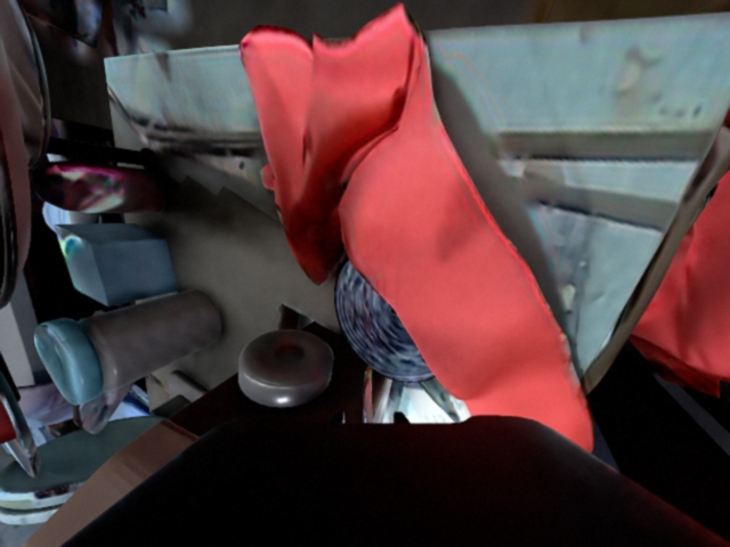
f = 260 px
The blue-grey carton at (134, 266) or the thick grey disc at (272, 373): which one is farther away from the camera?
the blue-grey carton
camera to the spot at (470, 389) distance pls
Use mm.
156 mm
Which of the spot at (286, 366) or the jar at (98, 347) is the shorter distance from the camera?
the spot at (286, 366)
